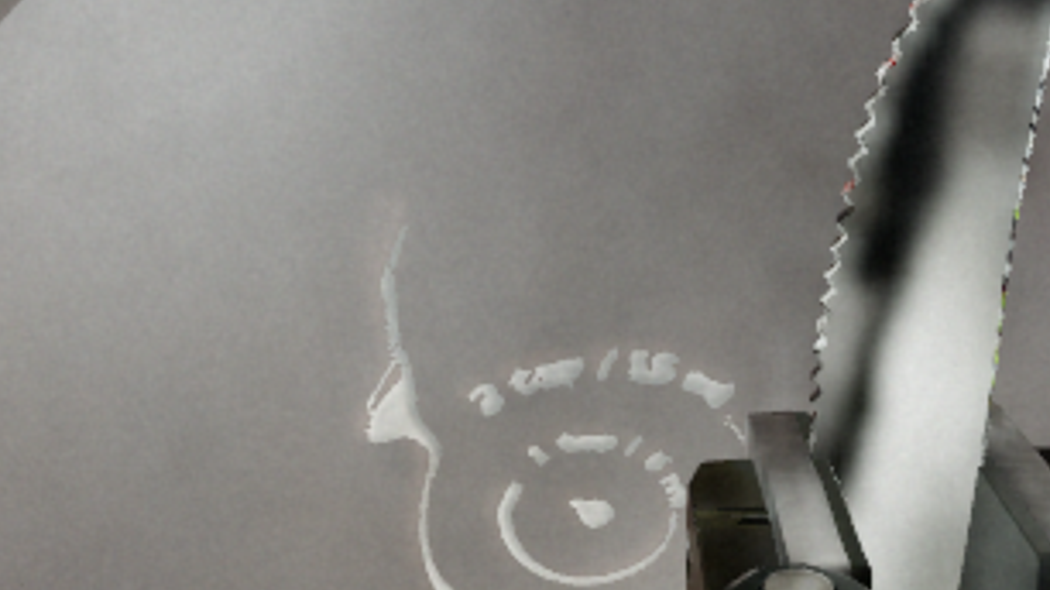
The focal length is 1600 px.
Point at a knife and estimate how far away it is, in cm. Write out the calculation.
Position in the image: (969, 125)
Edges: (827, 272), (1004, 299)
Size in pixels = √((1004 − 827)² + (299 − 272)²) = 179 px
Actual size ≈ 1.5 cm
Depth = focal length × actual size ÷ size in pixels = 1600 × 1.5 ÷ 179 = 13.4 cm
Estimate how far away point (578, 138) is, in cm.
22.5
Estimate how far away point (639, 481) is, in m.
0.25
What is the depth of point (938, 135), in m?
0.13
